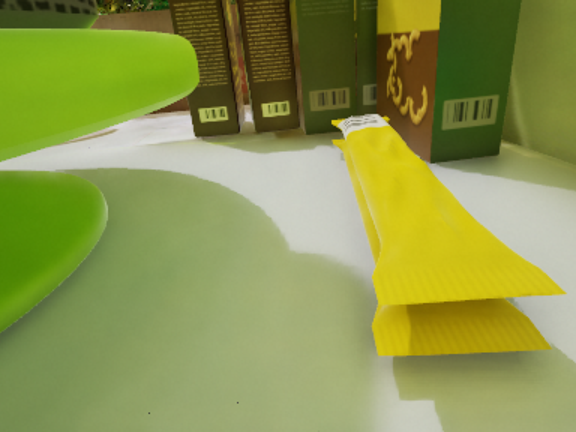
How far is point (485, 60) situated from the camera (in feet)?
0.567

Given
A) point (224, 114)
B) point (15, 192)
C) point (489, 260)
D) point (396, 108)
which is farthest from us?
point (224, 114)

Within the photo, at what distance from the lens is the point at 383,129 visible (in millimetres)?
169

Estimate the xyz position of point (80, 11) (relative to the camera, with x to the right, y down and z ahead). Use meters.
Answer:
(-0.078, -0.077, 0.144)

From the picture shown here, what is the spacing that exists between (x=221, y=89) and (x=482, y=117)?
0.609 feet

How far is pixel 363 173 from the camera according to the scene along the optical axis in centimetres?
12.4

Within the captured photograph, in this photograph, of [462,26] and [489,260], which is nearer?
[489,260]

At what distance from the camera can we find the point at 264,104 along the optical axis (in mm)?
287

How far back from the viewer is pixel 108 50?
0.237ft

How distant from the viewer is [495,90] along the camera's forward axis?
17.9 cm

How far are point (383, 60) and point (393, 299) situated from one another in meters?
0.212

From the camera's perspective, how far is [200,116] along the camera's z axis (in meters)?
0.293

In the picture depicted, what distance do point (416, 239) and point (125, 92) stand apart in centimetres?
6.8

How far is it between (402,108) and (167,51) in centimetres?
15.9

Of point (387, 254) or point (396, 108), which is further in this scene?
point (396, 108)

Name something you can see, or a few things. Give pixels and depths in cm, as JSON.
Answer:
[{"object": "yellow wrapped wafer", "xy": [402, 204], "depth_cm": 9.5}, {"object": "dark brown box", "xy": [273, 15], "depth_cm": 26.3}]

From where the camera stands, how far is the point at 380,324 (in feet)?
0.262

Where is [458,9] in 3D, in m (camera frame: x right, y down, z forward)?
(0.076, -0.092, 0.163)
